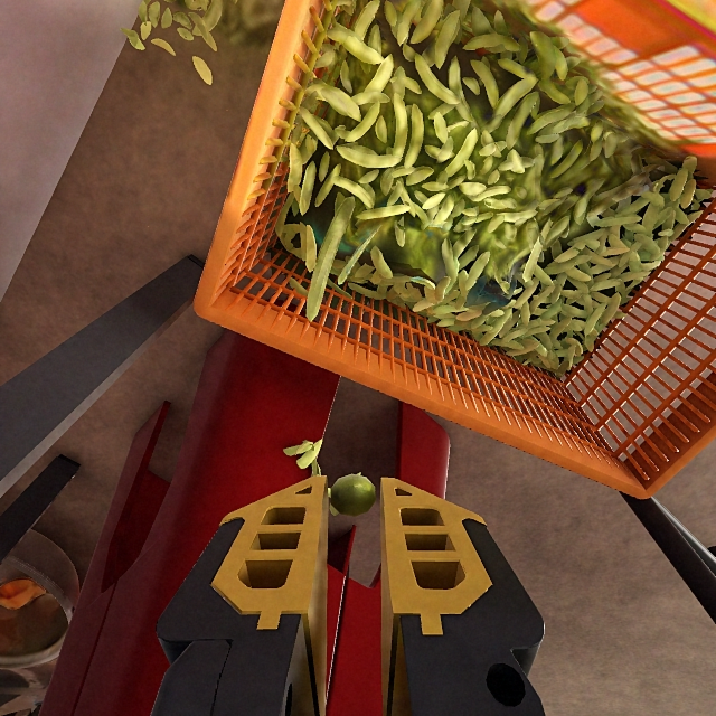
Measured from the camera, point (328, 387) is 56 centimetres away.
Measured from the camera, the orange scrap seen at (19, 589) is 89 centimetres away.
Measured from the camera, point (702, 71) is 33 centimetres away.
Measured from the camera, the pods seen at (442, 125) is 37 centimetres away.
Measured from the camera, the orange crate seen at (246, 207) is 35 centimetres away.
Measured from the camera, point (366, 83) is 42 centimetres away.
